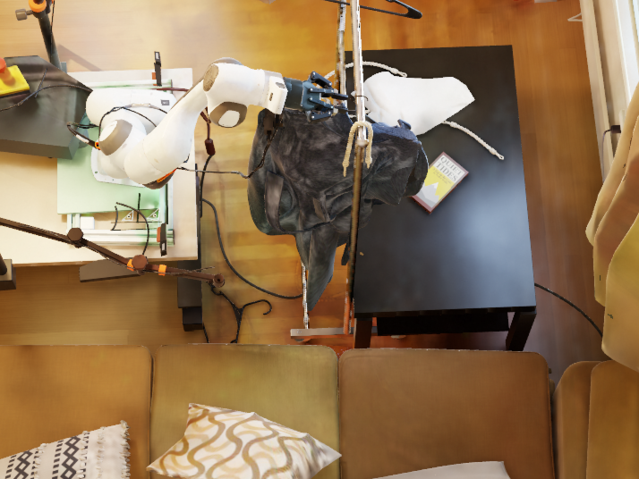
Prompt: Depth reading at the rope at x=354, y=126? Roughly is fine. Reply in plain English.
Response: 4.2 metres or so.

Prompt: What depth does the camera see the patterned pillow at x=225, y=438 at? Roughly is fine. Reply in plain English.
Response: Somewhere near 5.0 metres.

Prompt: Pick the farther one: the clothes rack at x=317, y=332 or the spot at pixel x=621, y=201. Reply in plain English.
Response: The clothes rack at x=317, y=332, by depth.

